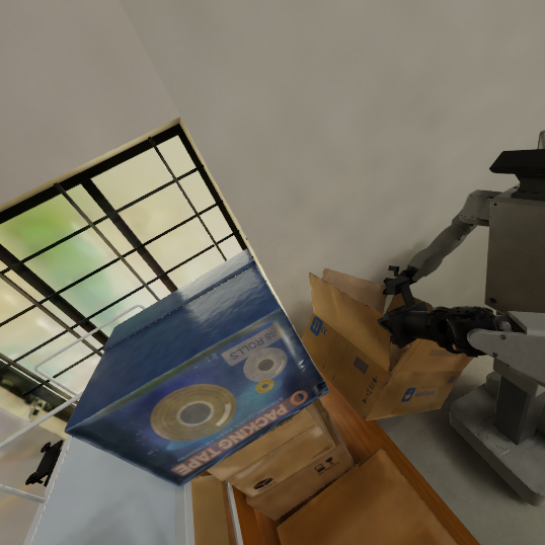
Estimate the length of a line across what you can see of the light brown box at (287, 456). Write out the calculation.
Physical size ≈ 31.5 cm
Edges: (245, 494), (325, 423)
Size in pixels = √((325 − 245)² + (494 − 423)²) = 107 px
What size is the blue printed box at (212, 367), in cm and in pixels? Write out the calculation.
Physical size ≈ 40.1 cm
Edges: (87, 443), (290, 321)
Size in pixels = √((290 − 87)² + (443 − 321)²) = 237 px
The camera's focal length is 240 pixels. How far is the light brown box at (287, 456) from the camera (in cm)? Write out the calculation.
Depth = focal length × physical size ÷ size in pixels = 240 × 31.5 ÷ 107 = 70.7 cm
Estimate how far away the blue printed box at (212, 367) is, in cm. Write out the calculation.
Depth = focal length × physical size ÷ size in pixels = 240 × 40.1 ÷ 237 = 40.6 cm
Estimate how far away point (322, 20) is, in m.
0.874
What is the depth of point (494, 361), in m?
1.079
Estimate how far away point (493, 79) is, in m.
1.254
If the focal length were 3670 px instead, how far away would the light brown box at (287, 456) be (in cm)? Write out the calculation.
Depth = focal length × physical size ÷ size in pixels = 3670 × 31.5 ÷ 107 = 1080.4 cm
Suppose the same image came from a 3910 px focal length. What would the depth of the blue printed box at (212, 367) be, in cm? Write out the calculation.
Depth = focal length × physical size ÷ size in pixels = 3910 × 40.1 ÷ 237 = 661.6 cm
